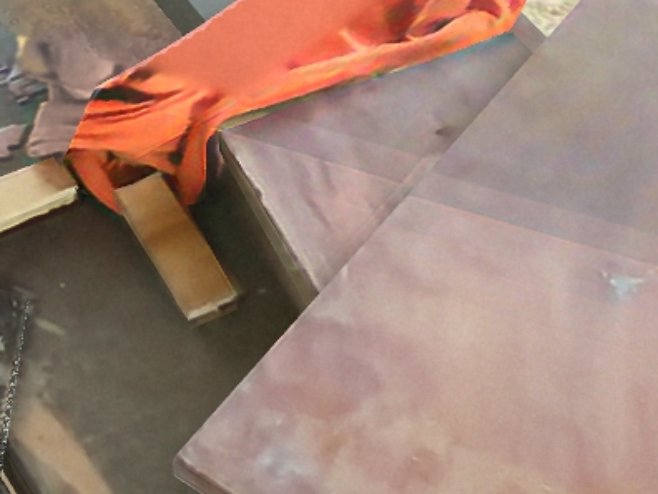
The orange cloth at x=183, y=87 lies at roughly 815 mm from the camera.
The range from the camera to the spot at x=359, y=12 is 838 mm.
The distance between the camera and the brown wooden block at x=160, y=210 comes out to 798 mm.
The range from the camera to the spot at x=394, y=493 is 659 mm.
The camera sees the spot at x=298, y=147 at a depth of 791 mm.
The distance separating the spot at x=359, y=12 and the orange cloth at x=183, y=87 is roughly 98 mm.
